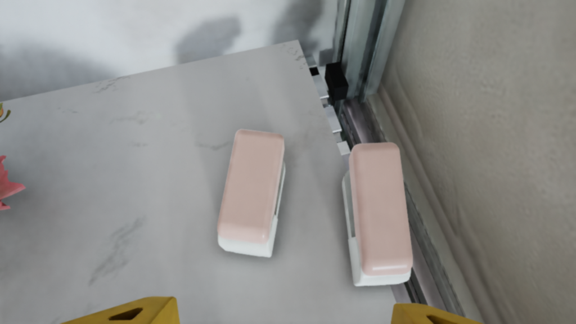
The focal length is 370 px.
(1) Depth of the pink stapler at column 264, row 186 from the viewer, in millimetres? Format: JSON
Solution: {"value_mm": 181}
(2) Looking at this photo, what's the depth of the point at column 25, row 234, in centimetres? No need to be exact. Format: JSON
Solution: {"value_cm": 21}
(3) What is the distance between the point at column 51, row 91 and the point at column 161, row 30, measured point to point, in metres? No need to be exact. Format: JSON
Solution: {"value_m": 0.09}
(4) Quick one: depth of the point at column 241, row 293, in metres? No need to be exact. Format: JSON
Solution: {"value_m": 0.20}
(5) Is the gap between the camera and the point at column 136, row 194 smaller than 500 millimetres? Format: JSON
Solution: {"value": true}
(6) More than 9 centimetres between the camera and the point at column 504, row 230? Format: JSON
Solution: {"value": true}
